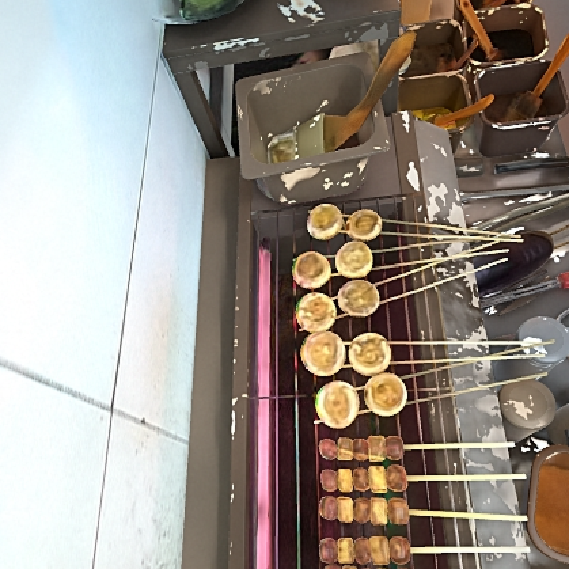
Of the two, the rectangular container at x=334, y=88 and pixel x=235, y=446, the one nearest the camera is pixel x=235, y=446.
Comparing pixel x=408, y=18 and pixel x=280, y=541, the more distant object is pixel x=408, y=18.
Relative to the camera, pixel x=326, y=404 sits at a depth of 19.8 in.
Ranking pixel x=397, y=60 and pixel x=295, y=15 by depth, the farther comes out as pixel x=295, y=15.
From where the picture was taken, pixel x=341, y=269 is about 22.3 in away.
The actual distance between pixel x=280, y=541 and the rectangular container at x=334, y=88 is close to 23.4 in.
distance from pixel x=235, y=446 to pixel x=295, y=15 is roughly 20.3 in
